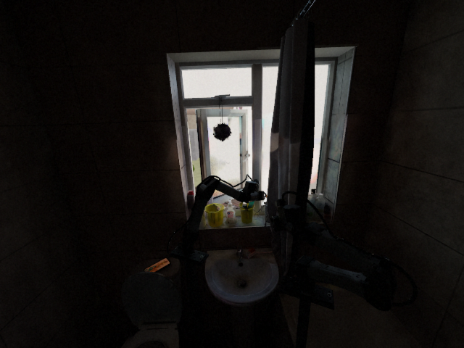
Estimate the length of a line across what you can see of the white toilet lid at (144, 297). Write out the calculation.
Real span: about 37.6 cm
Endpoints: (121, 299), (180, 296)
Apparent span = sqrt((180 - 121)^2 + (299 - 296)^2) = 59 px
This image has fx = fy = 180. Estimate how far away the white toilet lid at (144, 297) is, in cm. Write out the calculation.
Distance from the camera = focal length * real span / apparent span = 180 * 37.6 / 59 = 114.7 cm
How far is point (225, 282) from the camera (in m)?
1.21
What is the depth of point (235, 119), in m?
1.53
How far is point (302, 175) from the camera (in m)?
0.98
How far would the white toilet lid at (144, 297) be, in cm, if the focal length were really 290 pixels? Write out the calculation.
Distance from the camera = focal length * real span / apparent span = 290 * 37.6 / 59 = 184.8 cm
